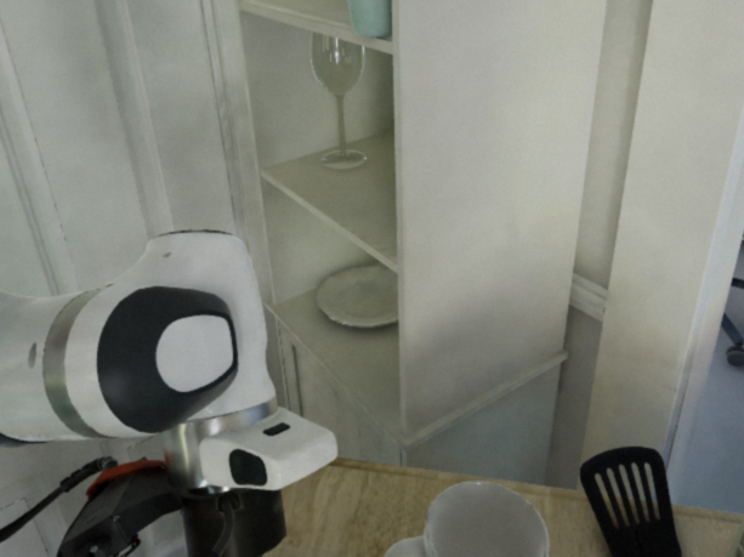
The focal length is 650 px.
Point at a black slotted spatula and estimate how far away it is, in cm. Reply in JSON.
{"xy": [640, 544], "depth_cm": 59.2}
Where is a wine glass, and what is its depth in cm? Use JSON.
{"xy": [329, 63], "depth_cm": 88.7}
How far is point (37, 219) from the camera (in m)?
1.025
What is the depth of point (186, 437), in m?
0.448
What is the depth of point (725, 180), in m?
0.688
